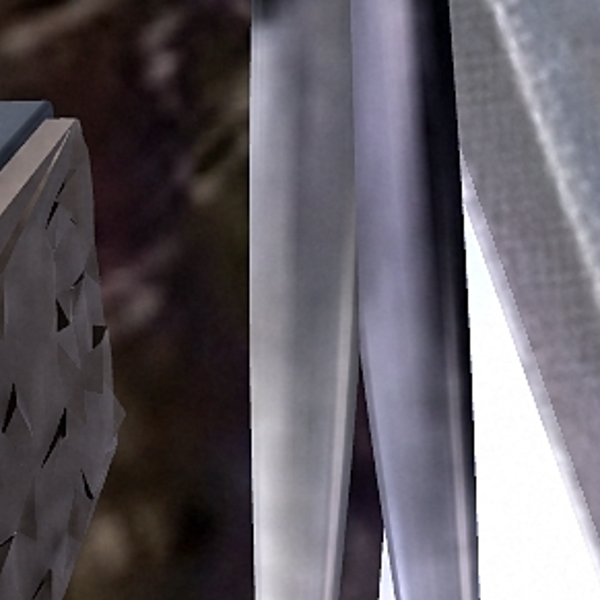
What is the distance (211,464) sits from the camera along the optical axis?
0.583 feet

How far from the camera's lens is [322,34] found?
3.45 inches

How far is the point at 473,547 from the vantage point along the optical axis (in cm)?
8.9

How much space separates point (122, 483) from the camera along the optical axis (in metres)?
0.18

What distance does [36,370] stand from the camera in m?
0.07

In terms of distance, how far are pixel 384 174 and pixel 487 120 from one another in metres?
0.10

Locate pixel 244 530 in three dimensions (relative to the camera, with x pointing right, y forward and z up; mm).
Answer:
(-8, 177, -34)

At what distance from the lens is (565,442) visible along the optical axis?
18.2 centimetres

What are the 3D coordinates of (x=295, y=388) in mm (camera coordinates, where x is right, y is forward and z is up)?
(0, 88, -7)

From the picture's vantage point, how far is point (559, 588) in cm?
18.1

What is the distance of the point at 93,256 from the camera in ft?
0.26

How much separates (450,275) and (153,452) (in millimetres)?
98
